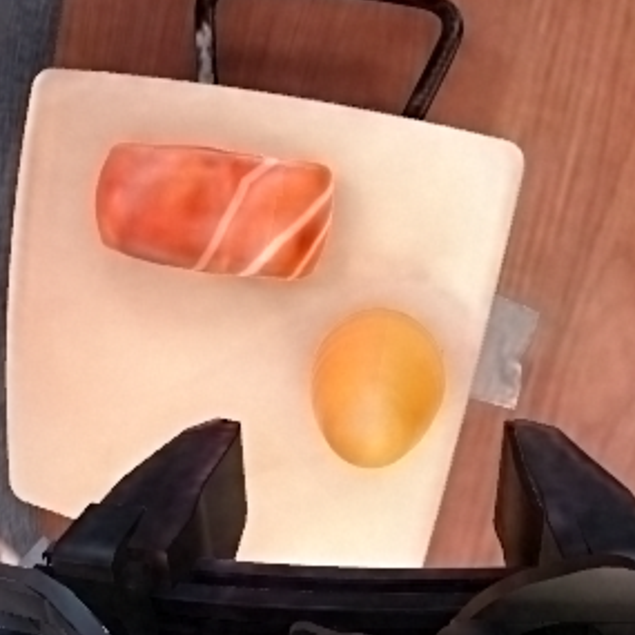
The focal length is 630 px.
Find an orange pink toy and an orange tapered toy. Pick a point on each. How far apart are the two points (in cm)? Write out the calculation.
Orange pink toy: pixel (230, 219), depth ~ 13.6 cm
Orange tapered toy: pixel (382, 364), depth ~ 13.7 cm
Difference in the image plane ~ 4.7 cm
Depth difference = 13.7 - 13.6 = 0.1 cm
Total distance = sqrt(difference in the image plane**2 + depth difference**2) = sqrt(4.7**2 + 0.1**2) = 4.7 cm
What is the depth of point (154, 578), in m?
0.08
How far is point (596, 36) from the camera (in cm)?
23.6
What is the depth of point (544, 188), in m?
0.25
